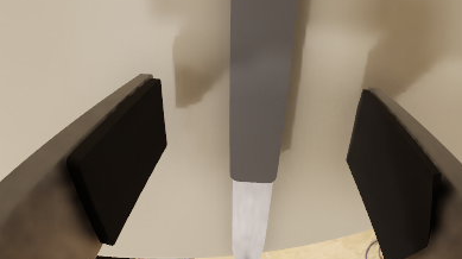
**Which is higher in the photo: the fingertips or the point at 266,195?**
the fingertips

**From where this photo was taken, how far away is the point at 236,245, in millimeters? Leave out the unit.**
113

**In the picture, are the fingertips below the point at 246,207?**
no

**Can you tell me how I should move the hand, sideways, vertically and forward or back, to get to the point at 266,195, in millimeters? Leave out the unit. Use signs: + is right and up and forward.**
4, -38, 9

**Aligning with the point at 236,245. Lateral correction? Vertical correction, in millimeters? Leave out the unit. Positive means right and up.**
-9, -72

